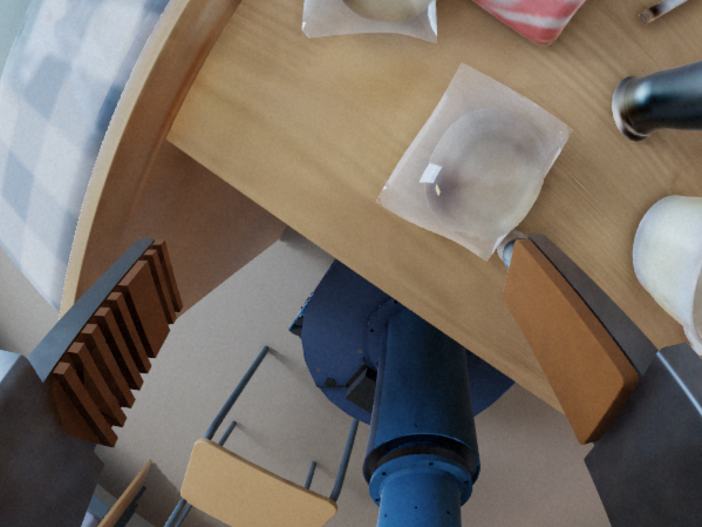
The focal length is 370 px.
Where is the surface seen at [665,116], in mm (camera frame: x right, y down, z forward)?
(175, -80, 142)

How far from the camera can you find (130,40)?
23.8 centimetres

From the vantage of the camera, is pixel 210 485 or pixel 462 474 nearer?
pixel 462 474

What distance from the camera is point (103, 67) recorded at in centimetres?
24.9

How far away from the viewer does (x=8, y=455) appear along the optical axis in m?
0.024

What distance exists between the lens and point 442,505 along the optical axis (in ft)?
1.130

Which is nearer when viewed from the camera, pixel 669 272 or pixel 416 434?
pixel 669 272

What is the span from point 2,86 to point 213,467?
3.021ft

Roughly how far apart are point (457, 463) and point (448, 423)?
5.7cm

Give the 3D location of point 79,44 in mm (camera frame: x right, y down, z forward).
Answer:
(-264, -211, 245)

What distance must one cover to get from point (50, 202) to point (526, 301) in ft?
1.410

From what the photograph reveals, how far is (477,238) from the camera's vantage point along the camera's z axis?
0.674 feet

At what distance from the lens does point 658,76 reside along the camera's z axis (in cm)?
13.8

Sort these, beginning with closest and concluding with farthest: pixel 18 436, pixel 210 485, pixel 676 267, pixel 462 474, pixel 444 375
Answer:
pixel 18 436, pixel 676 267, pixel 462 474, pixel 444 375, pixel 210 485

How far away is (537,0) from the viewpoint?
0.509ft

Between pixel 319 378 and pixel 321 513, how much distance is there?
37.0cm

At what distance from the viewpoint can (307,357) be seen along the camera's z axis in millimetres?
856

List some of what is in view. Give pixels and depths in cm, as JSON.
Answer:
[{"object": "wrapped bun", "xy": [463, 163], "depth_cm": 18.1}, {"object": "chair", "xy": [227, 481], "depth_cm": 82.3}, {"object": "pen", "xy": [662, 5], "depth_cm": 14.6}, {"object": "dark cylinder", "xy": [673, 99], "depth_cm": 12.7}]
